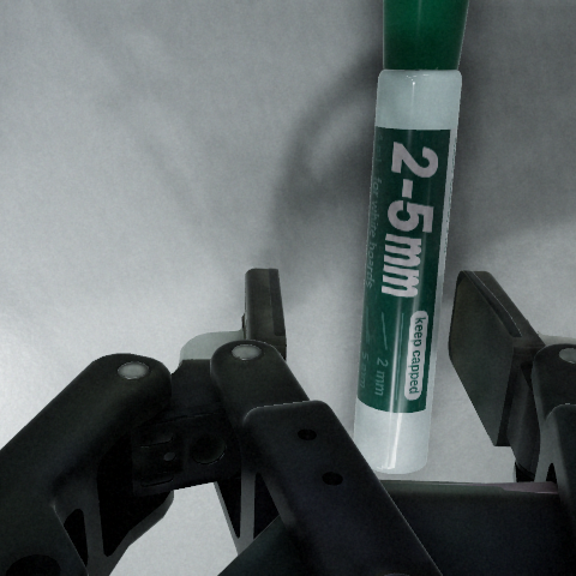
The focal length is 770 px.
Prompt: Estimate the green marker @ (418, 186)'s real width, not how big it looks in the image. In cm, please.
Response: 1.7 cm

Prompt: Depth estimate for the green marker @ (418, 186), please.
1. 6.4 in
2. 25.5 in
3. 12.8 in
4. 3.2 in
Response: 1

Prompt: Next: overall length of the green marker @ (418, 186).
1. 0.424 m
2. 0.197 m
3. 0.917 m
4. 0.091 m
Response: 4

